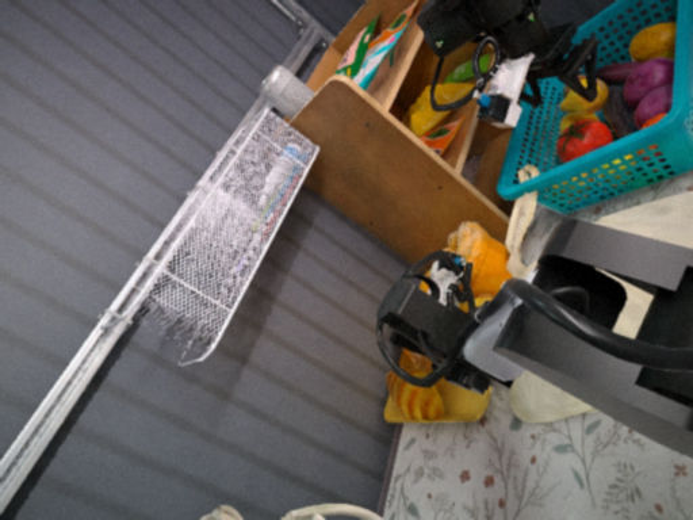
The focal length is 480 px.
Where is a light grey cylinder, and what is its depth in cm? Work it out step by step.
Location: (282, 91)
Edges: (273, 105), (297, 77)
Size in the image = sqrt((297 - 273)^2 + (105 - 77)^2) = 37 px
Physical size: about 5.7 cm
Depth = focal length * physical size / size in the image = 480 * 5.7 / 37 = 73.9 cm
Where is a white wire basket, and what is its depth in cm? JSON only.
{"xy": [226, 320], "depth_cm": 56.2}
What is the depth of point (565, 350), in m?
0.255
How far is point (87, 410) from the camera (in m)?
0.563
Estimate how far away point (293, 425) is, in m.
0.711
